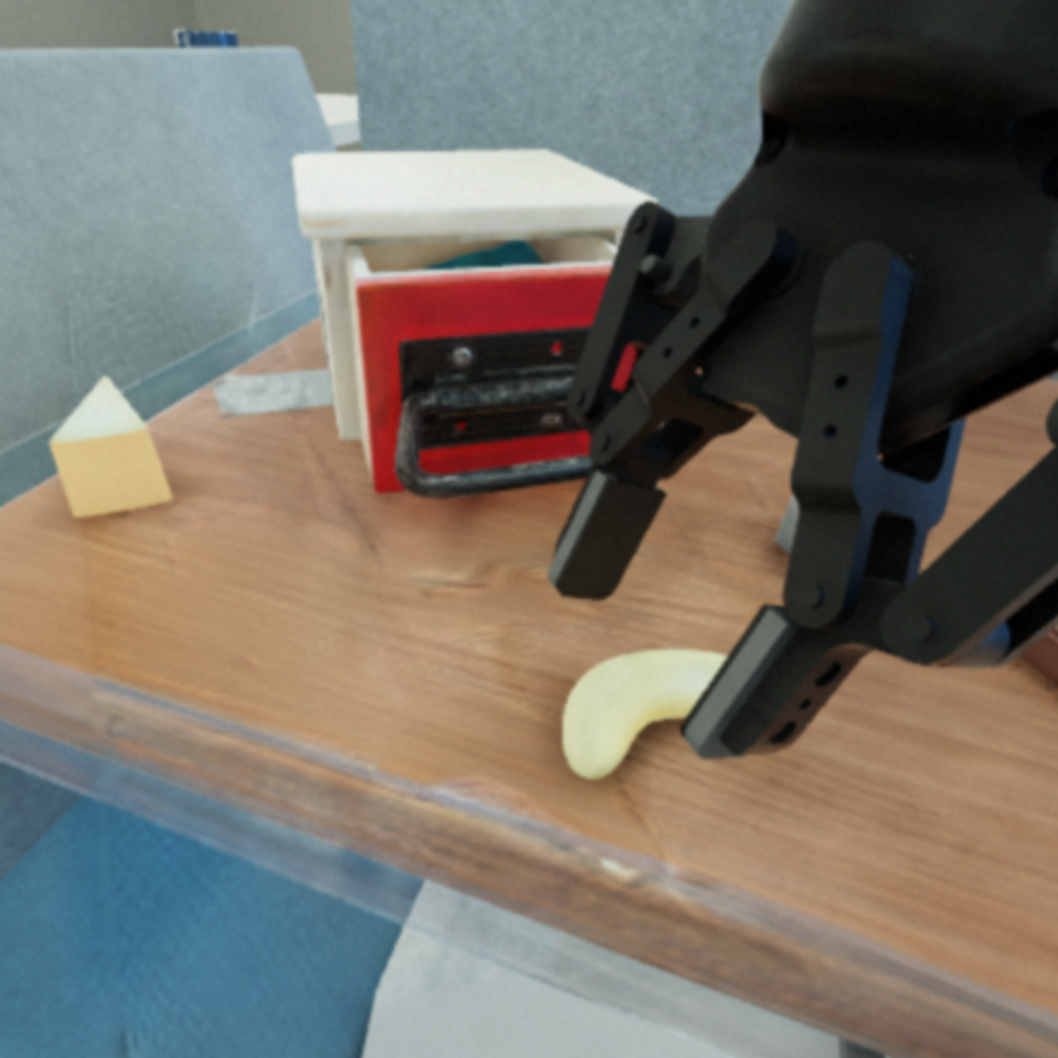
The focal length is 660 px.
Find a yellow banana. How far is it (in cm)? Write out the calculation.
Position in the image: (614, 724)
Opposite edges: (608, 658), (654, 720)
Span in the image = sqrt((654 - 608)^2 + (720 - 658)^2) = 77 px
Actual span: about 2.0 cm
Distance from the camera = focal length * actual span / span in the image = 660 * 2.0 / 77 = 17.1 cm
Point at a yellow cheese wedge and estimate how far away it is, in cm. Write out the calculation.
Position in the image: (109, 458)
Opposite edges: (86, 396), (124, 509)
Span in the image = sqrt((124 - 86)^2 + (509 - 396)^2) = 119 px
Actual span: about 4.9 cm
Distance from the camera = focal length * actual span / span in the image = 660 * 4.9 / 119 = 27.2 cm
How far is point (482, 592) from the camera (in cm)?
23.2
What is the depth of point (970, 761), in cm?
18.2
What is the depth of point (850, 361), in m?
0.12
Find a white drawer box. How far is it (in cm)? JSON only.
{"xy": [518, 198], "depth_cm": 27.0}
